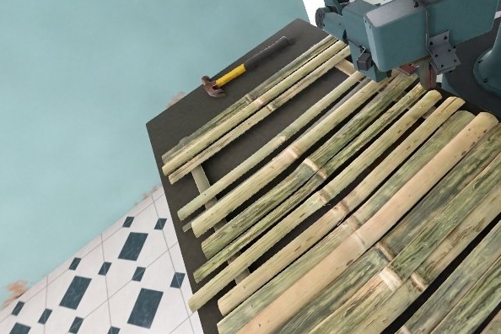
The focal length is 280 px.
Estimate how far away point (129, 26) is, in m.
1.00
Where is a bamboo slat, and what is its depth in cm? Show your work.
Position in the image: (400, 126)
Endpoints: (190, 309), (440, 93)
Size in the image = sqrt((440 - 190)**2 + (309 - 93)**2) = 330 px
Physical size ~ 60.3 cm
Depth = focal length * physical size / size in the image = 280 * 60.3 / 330 = 51.2 cm
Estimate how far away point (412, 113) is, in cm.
54.0
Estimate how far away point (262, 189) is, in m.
0.59
